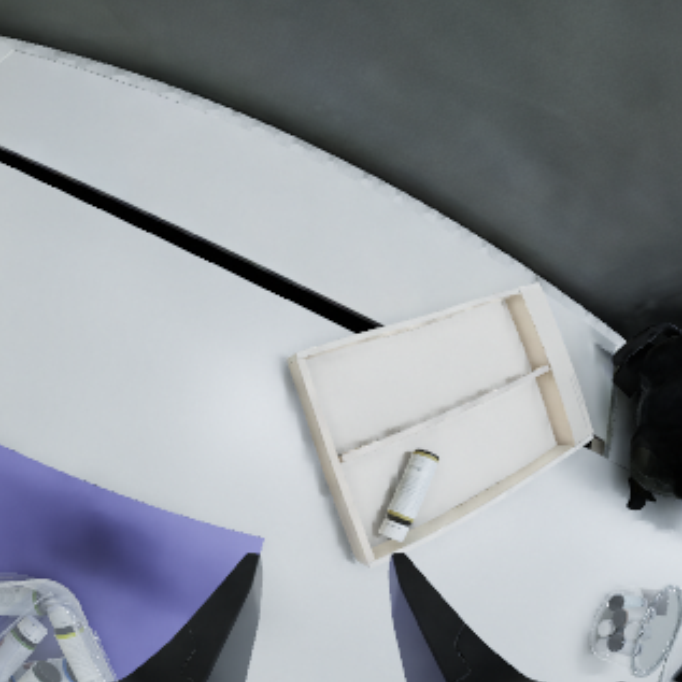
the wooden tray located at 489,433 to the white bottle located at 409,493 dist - 11.5 centimeters
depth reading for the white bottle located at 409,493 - 31.5 centimeters
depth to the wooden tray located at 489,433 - 38.0 centimeters
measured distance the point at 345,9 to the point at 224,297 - 26.1 centimeters
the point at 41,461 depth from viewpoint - 25.4 centimeters
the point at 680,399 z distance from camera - 34.7 centimeters
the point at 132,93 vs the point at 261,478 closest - The point at 261,478
